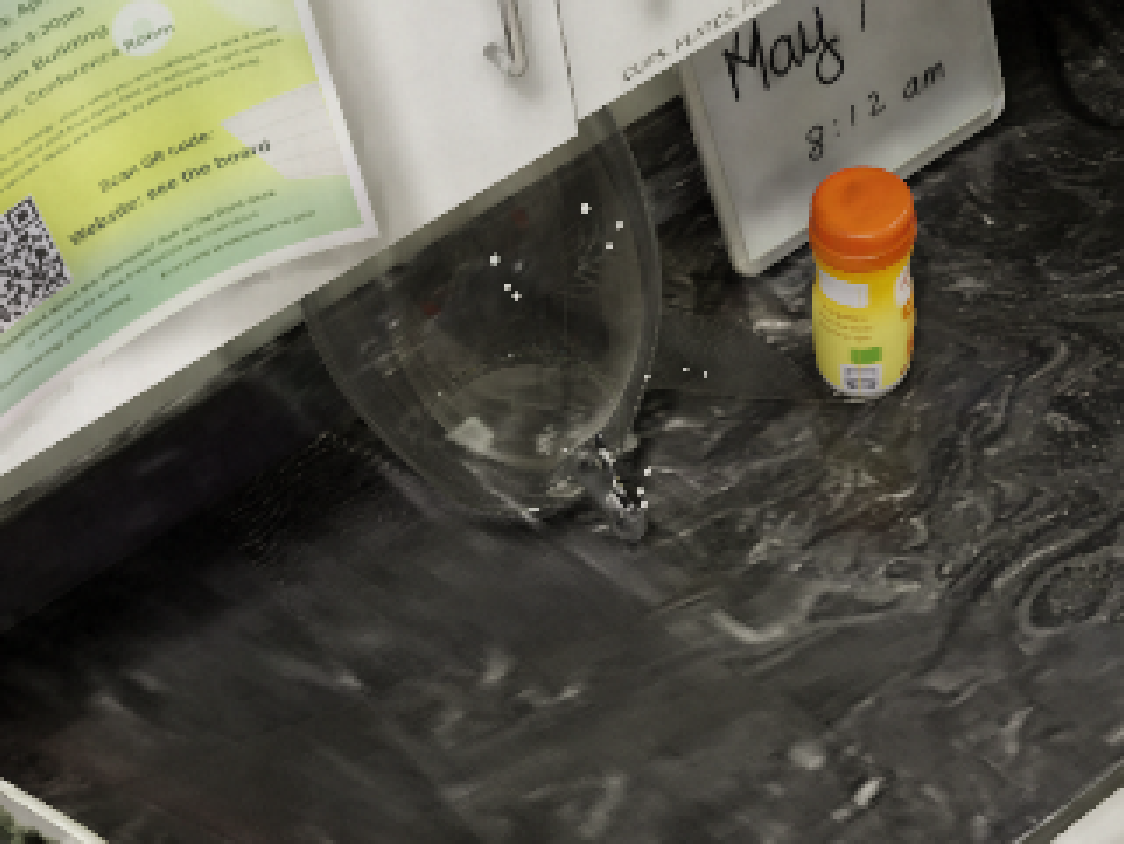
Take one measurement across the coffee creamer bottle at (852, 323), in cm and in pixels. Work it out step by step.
Actual size ~ 7.1 cm
Edge pixels: (813, 323), (913, 323)
Size in the image = 913 - 813 = 100 px
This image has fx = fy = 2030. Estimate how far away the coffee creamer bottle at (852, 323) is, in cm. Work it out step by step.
Distance = focal length * actual size / size in the image = 2030 * 7.1 / 100 = 144.1 cm
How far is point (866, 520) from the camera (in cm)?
144.9
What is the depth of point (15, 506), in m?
1.40
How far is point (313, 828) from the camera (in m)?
1.36
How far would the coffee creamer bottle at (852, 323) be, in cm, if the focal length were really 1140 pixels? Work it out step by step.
Distance = focal length * actual size / size in the image = 1140 * 7.1 / 100 = 80.9 cm
